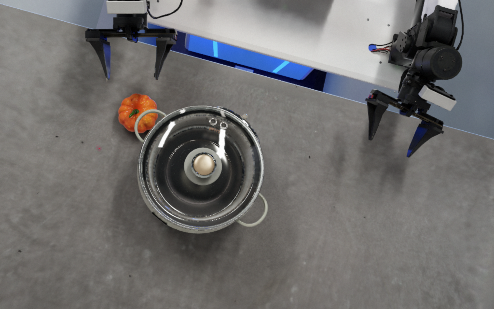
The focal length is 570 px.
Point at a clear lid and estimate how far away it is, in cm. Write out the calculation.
Location: (208, 191)
Edge pixels: (138, 167), (264, 167)
Size in the image = 264 - 138 = 126 px
Real size ~ 23.5 cm
Distance from the camera = focal length * real size / size in the image = 570 * 23.5 / 126 = 106.3 cm
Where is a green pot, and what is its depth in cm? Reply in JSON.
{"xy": [164, 222], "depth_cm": 111.2}
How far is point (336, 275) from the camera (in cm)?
121.5
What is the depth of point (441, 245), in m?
1.26
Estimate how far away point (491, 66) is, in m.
2.17
